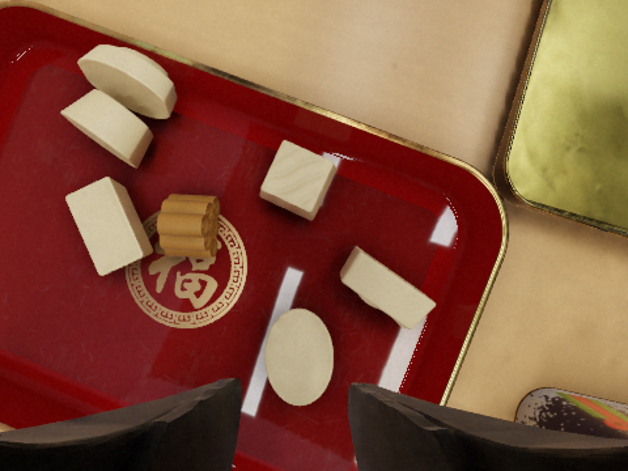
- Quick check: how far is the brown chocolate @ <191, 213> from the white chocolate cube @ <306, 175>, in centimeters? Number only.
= 4.9
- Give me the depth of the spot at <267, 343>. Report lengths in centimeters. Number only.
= 13.3
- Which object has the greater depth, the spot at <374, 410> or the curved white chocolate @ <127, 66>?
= curved white chocolate @ <127, 66>
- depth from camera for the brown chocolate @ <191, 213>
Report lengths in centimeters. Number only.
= 13.1
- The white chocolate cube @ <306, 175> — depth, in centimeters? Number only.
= 13.4
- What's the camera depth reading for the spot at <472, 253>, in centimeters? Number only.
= 14.3
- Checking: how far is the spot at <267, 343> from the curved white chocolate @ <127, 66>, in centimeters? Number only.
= 12.1
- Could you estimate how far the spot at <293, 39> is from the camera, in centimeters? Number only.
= 15.4
